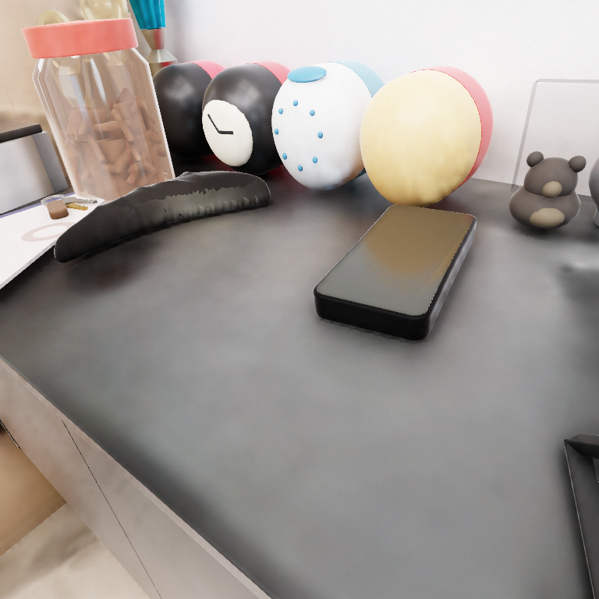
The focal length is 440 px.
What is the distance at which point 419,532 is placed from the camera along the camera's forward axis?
0.167m

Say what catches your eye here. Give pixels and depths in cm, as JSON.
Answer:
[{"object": "jar", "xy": [112, 86], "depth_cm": 42.1}, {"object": "bear figurine", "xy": [547, 196], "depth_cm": 34.2}, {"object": "black phone", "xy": [427, 253], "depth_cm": 30.7}]

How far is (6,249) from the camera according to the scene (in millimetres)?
382

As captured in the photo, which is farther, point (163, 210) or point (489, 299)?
point (163, 210)

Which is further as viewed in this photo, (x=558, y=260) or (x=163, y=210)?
(x=163, y=210)

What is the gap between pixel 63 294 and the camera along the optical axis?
0.336 m

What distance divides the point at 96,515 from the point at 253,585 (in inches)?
12.16

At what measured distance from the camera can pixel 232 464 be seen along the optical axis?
7.81 inches

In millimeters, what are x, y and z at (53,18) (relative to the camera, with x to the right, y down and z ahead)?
(-284, -324, 510)

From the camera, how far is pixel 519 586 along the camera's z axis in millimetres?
150

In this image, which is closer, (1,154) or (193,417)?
(193,417)

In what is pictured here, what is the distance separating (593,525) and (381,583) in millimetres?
78

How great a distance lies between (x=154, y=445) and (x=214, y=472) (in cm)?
3.5

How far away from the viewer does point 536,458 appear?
0.625 feet

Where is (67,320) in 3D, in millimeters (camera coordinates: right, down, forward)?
(-160, 15, 305)

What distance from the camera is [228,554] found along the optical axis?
16.5 centimetres

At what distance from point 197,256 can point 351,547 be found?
26.7 centimetres

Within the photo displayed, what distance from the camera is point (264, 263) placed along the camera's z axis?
1.166 ft
